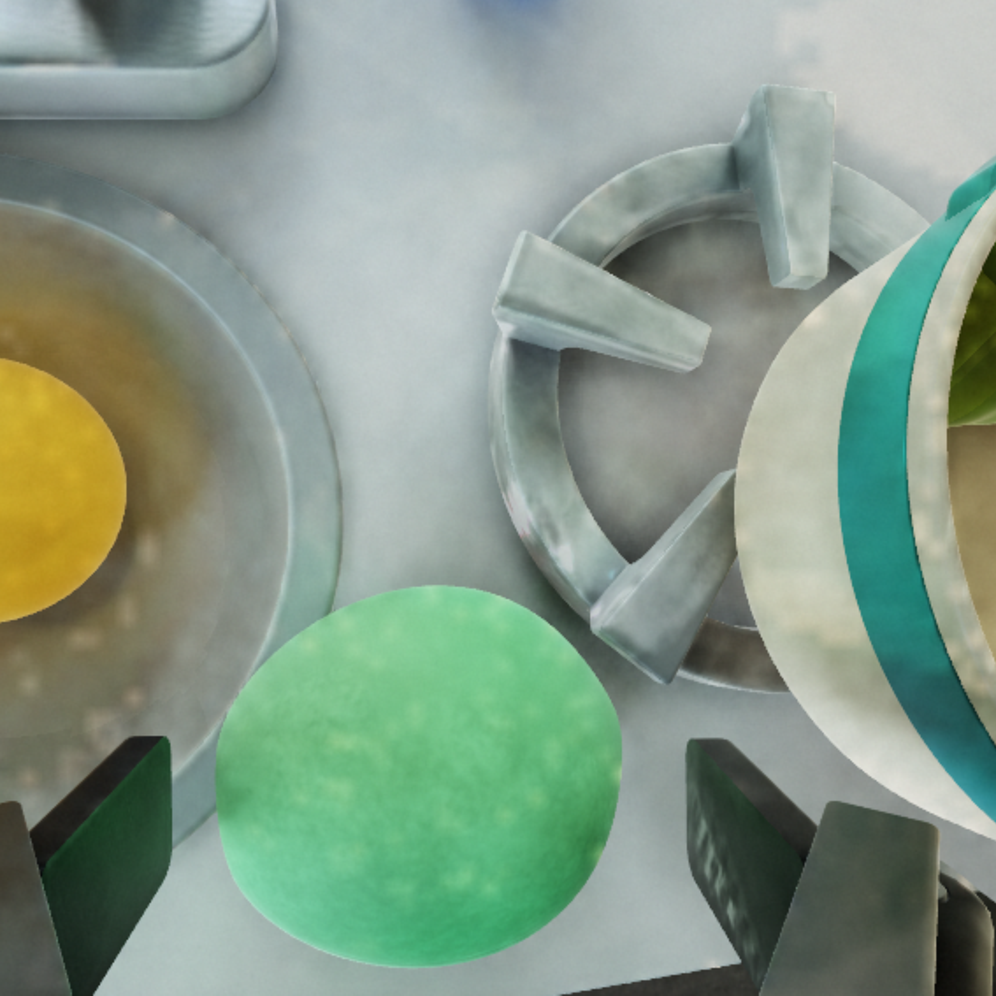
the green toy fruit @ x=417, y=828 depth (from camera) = 10.5 cm.
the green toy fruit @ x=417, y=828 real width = 6.4 cm.
